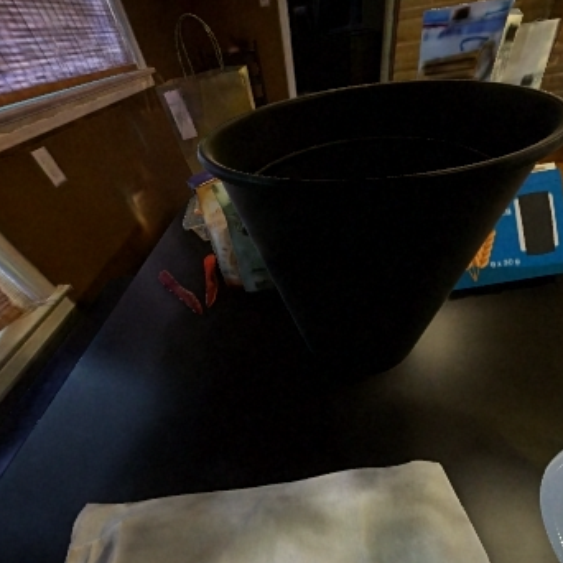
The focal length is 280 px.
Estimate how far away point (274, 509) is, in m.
0.264
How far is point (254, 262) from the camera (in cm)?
46.5
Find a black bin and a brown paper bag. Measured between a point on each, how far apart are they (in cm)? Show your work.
Black bin: at (325, 229), depth ≈ 17.5 cm
Brown paper bag: at (214, 93), depth ≈ 66.8 cm
Offset in the image plane ≈ 53.0 cm
Depth offset = 66.8 - 17.5 = 49.3 cm
Straight-line distance = √(offset in the image plane² + depth offset²) = √(53.0² + 49.3²) = 72.4 cm
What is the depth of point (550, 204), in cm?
42.3
